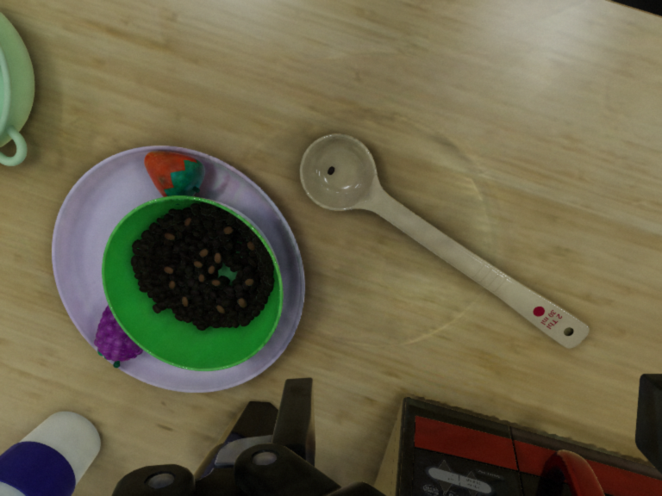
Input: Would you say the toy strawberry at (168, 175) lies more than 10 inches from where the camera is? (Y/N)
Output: Y
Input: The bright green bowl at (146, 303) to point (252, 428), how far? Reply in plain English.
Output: The 3D distance between the bright green bowl at (146, 303) and point (252, 428) comes to 6.1 inches.
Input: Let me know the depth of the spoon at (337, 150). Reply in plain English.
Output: The spoon at (337, 150) is at a depth of 19.5 inches.
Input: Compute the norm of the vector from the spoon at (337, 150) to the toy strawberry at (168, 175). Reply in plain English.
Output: The distance of the spoon at (337, 150) from the toy strawberry at (168, 175) is about 5.7 inches.
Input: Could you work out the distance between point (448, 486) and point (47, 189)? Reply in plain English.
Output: The actual distance between point (448, 486) and point (47, 189) is close to 17.6 inches.
